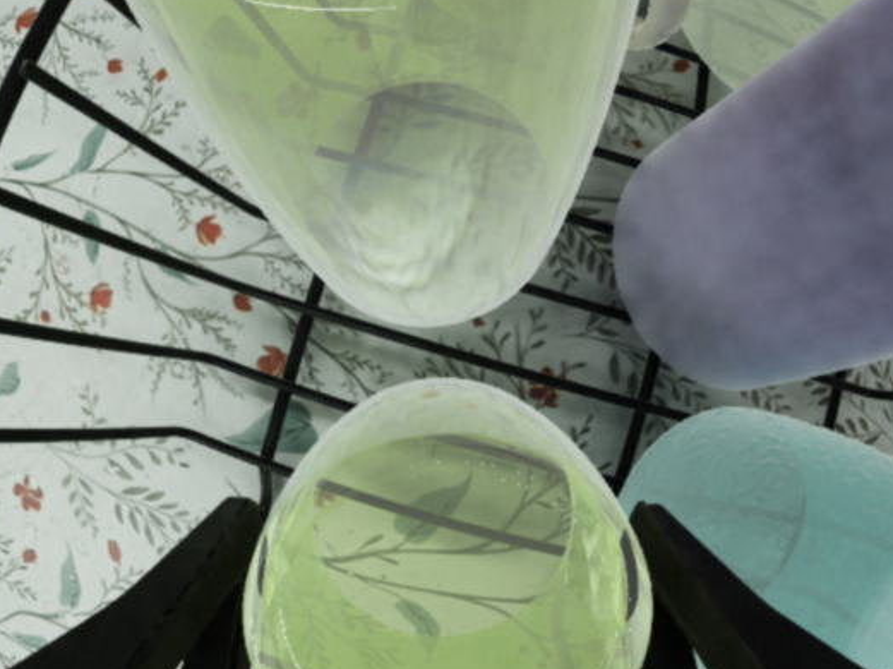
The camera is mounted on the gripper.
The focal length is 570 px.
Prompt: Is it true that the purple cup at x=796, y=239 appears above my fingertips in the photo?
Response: Yes.

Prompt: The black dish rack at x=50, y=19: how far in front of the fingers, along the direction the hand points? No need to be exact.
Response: 0.04 m.

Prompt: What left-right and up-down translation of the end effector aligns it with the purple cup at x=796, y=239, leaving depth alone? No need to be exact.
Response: Right by 0.06 m, up by 0.05 m.

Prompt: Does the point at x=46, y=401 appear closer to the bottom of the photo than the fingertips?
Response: No.

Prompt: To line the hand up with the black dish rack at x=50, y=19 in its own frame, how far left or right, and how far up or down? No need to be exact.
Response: Left by 0.08 m, up by 0.09 m.

